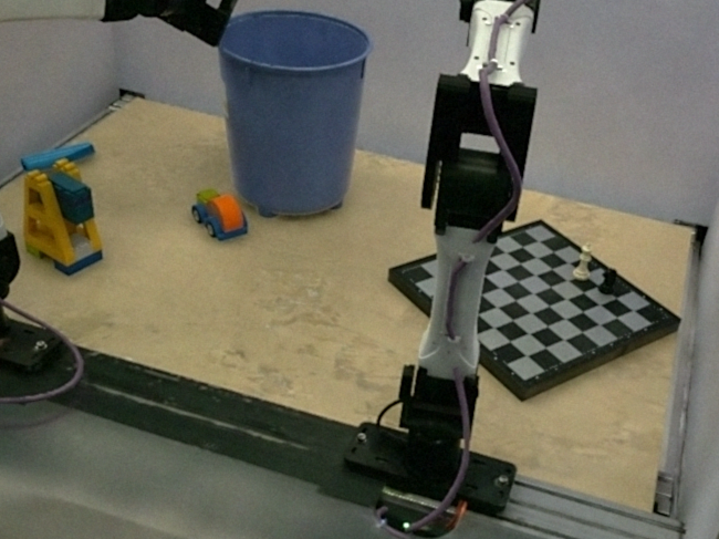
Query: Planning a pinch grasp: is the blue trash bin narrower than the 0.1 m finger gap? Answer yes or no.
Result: No.
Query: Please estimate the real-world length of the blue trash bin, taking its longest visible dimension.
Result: 0.34 m.
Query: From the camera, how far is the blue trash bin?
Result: 1.36 m.
